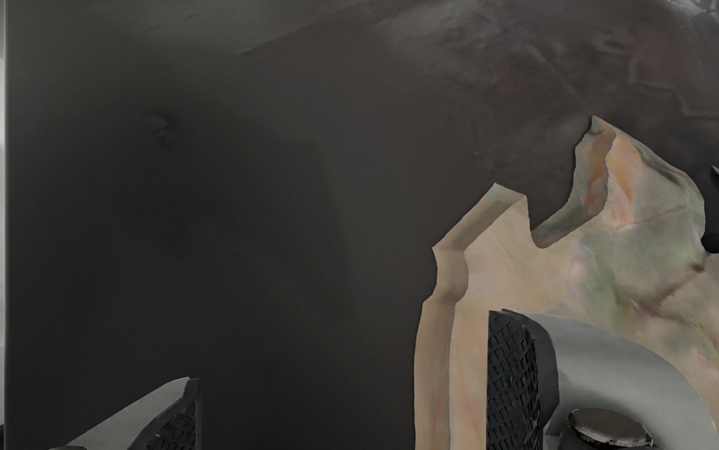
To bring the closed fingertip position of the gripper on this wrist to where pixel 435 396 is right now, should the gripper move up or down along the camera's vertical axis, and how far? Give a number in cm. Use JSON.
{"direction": "down", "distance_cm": 2.1}

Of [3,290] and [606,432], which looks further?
[3,290]

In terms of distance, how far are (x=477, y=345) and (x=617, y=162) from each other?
0.344ft

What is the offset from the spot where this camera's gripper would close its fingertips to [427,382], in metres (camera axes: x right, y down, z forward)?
(0.030, 0.017, 0.053)

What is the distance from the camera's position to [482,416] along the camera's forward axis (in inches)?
5.45

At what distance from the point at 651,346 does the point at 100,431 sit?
0.171 m

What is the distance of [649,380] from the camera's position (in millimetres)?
51

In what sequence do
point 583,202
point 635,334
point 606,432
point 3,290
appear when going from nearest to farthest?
point 606,432
point 635,334
point 583,202
point 3,290

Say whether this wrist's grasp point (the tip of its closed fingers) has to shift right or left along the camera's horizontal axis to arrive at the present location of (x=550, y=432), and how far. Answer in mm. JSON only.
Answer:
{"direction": "right", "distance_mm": 29}

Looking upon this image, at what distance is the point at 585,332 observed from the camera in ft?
0.198

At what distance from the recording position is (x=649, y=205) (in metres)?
0.165

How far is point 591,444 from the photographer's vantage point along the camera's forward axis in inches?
1.63

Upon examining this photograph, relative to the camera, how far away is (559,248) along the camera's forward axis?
16.0 centimetres

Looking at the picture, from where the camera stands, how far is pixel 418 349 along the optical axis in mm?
156

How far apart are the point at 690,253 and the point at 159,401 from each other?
18.9cm

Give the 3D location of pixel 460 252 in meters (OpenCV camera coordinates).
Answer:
(0.043, 0.012, 0.165)

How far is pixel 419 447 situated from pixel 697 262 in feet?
0.428

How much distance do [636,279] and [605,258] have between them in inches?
0.56

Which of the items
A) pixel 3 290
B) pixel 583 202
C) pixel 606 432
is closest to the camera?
pixel 606 432

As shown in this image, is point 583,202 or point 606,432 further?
point 583,202

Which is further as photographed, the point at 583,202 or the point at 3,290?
the point at 3,290

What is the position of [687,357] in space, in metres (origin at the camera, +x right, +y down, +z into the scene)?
(0.119, 0.048, 0.141)

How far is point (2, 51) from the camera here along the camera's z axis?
37.8 centimetres

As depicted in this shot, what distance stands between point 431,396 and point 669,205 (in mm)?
126

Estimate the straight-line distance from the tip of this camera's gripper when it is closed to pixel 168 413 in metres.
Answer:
0.042

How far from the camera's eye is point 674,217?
0.160 m

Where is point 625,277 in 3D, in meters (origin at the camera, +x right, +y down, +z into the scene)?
(0.107, 0.021, 0.156)
